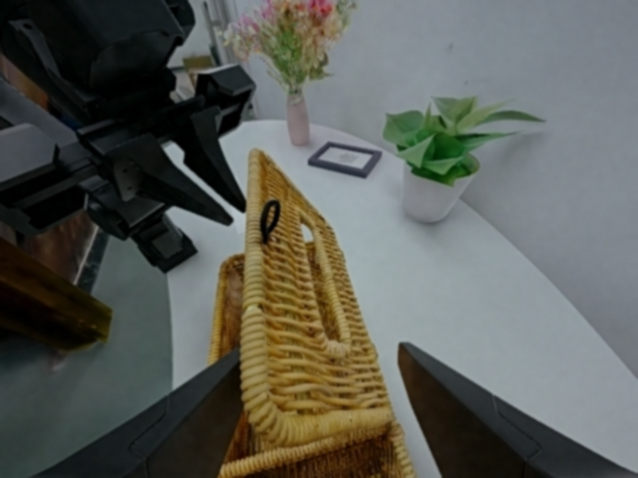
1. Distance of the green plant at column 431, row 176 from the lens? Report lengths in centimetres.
~30.6 cm.
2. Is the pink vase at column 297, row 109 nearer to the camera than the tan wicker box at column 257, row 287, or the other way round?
The tan wicker box.
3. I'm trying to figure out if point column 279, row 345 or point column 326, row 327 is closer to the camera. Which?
Point column 279, row 345.
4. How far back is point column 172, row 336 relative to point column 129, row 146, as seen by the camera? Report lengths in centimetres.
~15.8 cm.
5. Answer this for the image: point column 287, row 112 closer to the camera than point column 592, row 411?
No.
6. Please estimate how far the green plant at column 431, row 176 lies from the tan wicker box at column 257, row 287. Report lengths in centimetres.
~30.0 cm.
